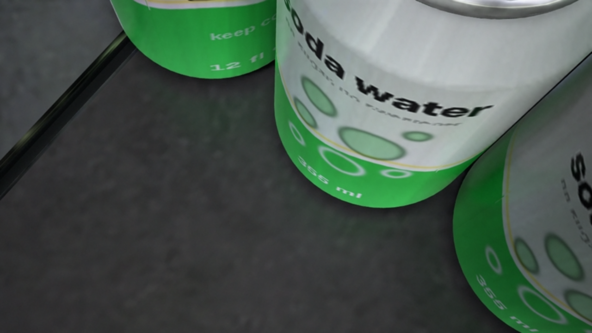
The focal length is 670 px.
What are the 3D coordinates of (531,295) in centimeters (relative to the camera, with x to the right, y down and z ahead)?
(5.7, 3.1, 16.1)

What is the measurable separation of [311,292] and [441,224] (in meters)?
0.047

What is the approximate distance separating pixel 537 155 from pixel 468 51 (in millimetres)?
43

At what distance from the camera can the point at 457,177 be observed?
217 millimetres

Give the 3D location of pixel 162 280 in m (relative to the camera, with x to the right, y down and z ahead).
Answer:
(-0.041, 0.035, 0.204)

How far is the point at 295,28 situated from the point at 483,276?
9.4 cm

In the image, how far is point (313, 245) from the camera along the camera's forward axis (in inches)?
8.23

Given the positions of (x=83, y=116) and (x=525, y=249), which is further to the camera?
(x=83, y=116)

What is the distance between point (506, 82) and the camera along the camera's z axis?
11.1cm

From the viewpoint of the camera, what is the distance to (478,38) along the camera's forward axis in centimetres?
10.4

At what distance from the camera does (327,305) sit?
0.204 m

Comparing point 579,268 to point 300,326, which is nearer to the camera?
point 579,268

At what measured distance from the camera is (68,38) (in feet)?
0.738

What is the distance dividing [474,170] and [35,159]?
0.137 meters

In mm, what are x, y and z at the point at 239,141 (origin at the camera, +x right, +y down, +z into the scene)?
(-18, -8, 217)

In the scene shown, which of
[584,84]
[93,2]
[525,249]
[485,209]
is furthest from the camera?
[93,2]

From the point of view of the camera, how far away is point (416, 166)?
6.18 inches

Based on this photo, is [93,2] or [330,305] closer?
[330,305]

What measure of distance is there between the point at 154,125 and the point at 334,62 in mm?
110

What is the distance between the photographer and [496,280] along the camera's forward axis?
0.575ft

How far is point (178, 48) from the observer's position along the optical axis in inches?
7.59

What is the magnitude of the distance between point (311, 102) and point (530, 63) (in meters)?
0.053

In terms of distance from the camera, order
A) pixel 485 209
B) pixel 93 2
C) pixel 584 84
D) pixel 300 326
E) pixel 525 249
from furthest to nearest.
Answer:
pixel 93 2 → pixel 300 326 → pixel 485 209 → pixel 525 249 → pixel 584 84
